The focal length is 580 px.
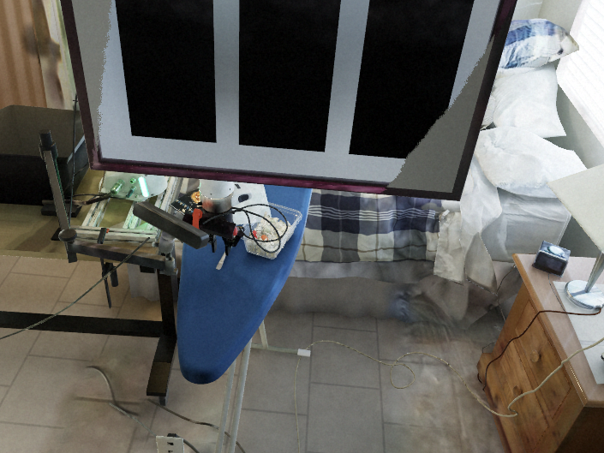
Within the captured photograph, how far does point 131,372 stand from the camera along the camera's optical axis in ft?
7.893

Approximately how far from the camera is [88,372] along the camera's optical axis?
2.386 m

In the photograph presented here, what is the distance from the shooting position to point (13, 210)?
6.262 feet

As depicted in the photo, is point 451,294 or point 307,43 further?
point 451,294

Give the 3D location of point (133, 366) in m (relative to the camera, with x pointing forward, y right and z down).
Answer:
(2.427, -0.706, 0.587)

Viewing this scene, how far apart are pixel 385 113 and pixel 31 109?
1577 mm

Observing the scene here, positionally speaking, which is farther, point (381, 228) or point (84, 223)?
point (381, 228)

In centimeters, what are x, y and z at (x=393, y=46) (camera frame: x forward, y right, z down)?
(85.8, 13.5, -26.5)

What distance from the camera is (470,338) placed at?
269.8 centimetres

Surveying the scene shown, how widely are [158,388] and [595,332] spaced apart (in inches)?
60.18

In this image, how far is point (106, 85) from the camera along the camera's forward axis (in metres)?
0.922

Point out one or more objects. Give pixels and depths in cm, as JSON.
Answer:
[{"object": "brown wooden furniture", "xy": [530, 404], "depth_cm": 206.6}, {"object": "alarm clock", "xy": [547, 259], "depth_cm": 205.7}, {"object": "table lamp", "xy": [591, 201], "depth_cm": 171.1}]

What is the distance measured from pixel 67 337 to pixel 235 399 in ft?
2.633

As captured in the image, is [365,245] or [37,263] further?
[37,263]

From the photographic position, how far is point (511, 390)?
7.304 ft

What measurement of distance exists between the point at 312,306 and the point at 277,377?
16.56 inches

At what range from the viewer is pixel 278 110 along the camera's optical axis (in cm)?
93.2

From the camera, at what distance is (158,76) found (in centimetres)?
90.7
